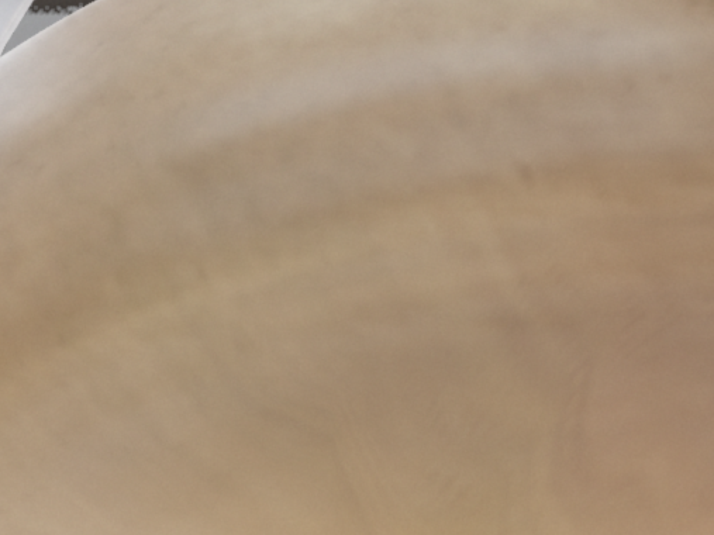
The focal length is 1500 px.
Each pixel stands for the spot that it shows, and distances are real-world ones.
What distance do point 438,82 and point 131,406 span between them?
2.1 cm

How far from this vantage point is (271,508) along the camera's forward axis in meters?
0.07

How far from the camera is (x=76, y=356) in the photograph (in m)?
0.07

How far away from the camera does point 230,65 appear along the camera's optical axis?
0.07 metres

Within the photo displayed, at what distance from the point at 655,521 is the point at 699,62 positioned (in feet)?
0.08

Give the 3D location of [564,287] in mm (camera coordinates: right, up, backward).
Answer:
(9, -1, -69)

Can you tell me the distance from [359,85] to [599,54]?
1.1 centimetres

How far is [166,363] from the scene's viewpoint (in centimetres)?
7.1

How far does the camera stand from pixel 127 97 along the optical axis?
0.07 m

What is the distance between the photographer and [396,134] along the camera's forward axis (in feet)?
0.22

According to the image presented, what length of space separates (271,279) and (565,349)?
14 mm

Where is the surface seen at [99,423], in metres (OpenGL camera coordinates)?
(-0.012, -0.007, -0.072)

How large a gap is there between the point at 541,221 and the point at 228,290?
0.57 inches

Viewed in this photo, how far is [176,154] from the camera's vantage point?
6.9 centimetres

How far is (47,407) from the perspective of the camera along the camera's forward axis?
0.236 feet

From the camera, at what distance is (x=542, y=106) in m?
0.07

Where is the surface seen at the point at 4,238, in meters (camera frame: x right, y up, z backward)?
(-0.017, 0.001, -0.071)
